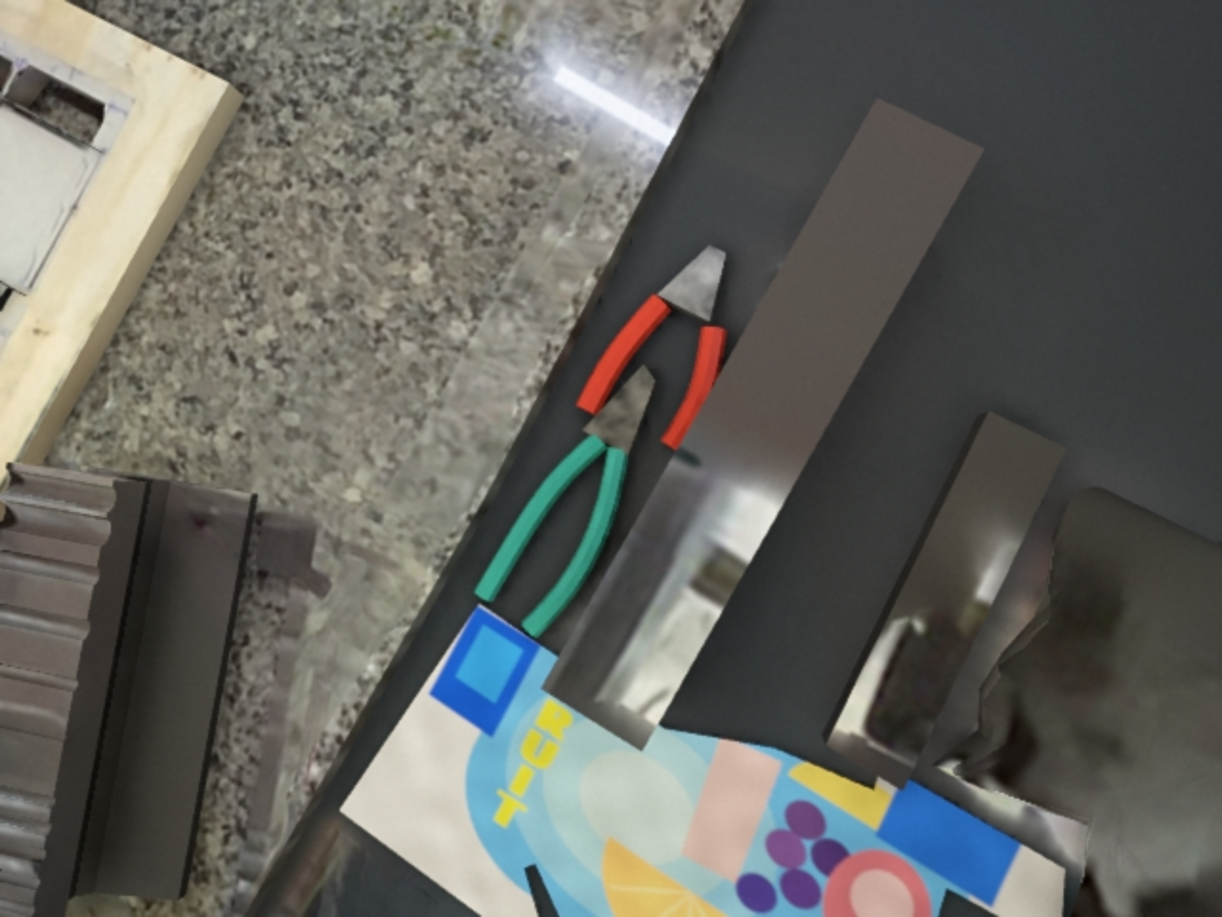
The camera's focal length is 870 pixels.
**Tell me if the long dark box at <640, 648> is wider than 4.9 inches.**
no

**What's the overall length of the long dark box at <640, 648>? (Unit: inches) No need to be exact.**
13 inches

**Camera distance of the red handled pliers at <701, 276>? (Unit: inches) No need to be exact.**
20 inches

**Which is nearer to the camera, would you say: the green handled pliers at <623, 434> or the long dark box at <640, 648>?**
the long dark box

